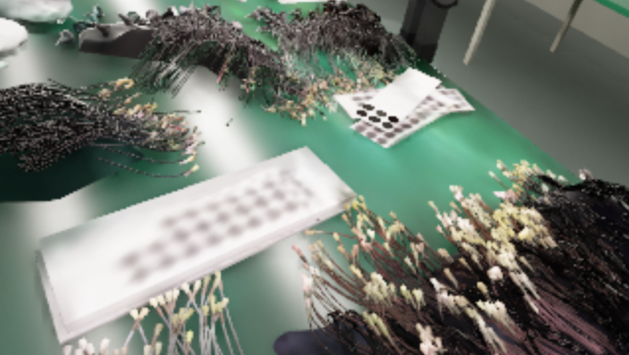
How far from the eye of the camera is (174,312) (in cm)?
56.8

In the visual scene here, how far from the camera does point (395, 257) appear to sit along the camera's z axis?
2.210 feet

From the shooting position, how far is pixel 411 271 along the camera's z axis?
657mm

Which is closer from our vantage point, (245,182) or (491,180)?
(245,182)

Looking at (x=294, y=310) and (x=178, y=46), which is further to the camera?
(x=178, y=46)

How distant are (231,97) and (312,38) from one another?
0.30 m

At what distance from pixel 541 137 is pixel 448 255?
6.993 ft

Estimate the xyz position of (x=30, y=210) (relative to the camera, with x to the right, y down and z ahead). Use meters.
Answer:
(-0.381, 0.045, 0.664)

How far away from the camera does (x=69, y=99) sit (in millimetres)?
777

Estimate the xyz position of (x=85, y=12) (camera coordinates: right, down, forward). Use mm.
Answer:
(-516, -377, 1119)

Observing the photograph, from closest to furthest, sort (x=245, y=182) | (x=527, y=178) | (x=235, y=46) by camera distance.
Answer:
1. (x=245, y=182)
2. (x=527, y=178)
3. (x=235, y=46)

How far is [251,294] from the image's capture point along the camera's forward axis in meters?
0.60

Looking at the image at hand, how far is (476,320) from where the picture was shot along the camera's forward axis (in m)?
0.56

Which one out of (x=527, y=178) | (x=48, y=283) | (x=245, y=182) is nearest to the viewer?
(x=48, y=283)

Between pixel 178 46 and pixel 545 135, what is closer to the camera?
pixel 178 46

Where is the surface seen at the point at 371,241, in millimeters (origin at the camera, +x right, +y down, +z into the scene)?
(90, 99, 680)

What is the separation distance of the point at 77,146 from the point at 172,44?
39.2cm

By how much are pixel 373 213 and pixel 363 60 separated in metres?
0.55

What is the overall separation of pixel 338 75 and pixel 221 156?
388mm

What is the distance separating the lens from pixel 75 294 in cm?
54.8

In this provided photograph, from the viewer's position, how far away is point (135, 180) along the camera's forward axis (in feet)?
2.40

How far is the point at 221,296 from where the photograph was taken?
57.7 cm

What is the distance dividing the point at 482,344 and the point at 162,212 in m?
0.46
